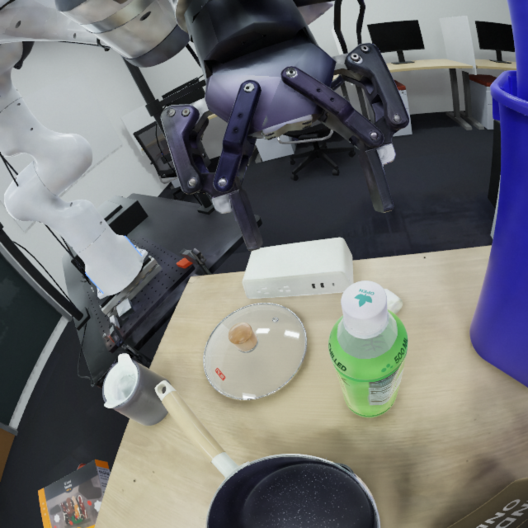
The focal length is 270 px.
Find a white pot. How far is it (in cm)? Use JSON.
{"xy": [250, 505], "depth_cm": 22.7}
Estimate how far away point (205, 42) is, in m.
0.11
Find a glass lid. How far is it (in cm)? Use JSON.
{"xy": [252, 341], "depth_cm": 35.8}
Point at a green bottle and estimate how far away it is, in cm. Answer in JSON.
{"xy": [365, 389], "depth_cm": 19.4}
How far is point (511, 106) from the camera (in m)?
0.09
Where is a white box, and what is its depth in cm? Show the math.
Position in the image: (279, 280)
Edges: (245, 273), (352, 264)
Size in pixels = √((352 − 245)² + (273 − 264)²) = 107 px
Physical size ≈ 17.9 cm
Distance from the camera = focal length × physical size ÷ size in pixels = 270 × 17.9 ÷ 107 = 45.2 cm
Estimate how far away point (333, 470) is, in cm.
23.3
